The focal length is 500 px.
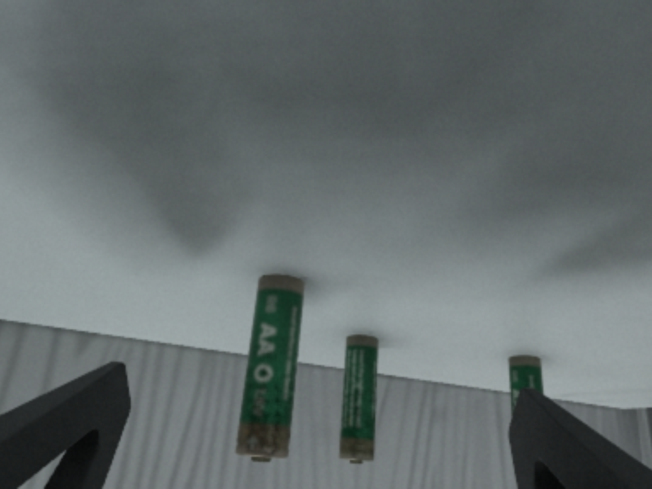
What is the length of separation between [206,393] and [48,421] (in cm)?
19.8

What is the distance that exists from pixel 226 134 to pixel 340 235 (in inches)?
1.68

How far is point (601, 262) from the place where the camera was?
119 mm

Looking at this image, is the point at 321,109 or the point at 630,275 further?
the point at 630,275

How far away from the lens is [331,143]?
0.082 m

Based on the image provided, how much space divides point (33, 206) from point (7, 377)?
0.559 ft

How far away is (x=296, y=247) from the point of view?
12.5 centimetres

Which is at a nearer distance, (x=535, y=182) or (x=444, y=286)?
(x=535, y=182)

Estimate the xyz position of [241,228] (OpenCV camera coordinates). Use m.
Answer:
(-0.020, -0.004, 0.117)

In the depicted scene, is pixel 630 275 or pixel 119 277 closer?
pixel 630 275

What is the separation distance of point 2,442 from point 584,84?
0.317 ft

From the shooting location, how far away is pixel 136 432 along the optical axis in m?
0.257

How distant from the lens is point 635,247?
0.360ft

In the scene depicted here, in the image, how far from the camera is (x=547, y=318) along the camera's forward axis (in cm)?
16.8

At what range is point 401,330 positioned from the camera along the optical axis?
0.200 metres

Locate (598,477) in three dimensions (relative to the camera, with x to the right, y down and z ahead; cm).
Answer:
(4.2, 3.6, 7.6)

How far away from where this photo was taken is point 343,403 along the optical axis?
0.202m
